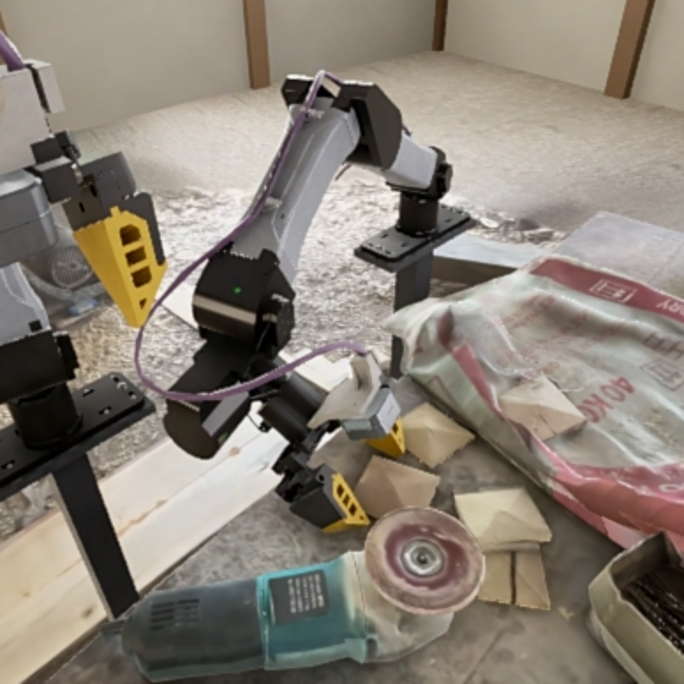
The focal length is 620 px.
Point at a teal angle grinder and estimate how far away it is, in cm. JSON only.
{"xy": [367, 593], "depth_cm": 44.9}
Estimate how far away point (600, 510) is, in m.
0.524
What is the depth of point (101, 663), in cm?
48.5
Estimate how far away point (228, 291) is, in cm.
52.4
